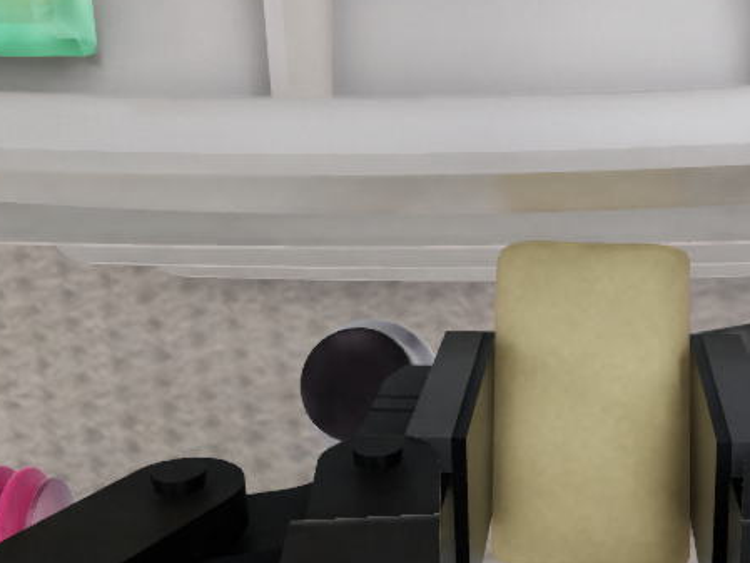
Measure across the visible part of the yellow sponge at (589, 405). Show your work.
Physical size ≈ 2.5 cm
Opposite edges: (494, 405), (689, 405)
Size in the image = 689 - 494 = 195 px
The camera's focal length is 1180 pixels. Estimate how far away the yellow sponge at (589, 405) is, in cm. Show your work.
Depth = focal length · physical size / size in the image = 1180 · 2.5 / 195 = 15.1 cm
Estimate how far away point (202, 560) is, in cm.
10.7
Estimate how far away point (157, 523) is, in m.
0.105
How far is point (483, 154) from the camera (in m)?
0.120
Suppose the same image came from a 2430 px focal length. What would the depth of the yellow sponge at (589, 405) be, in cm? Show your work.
Depth = focal length · physical size / size in the image = 2430 · 2.5 / 195 = 31.2 cm
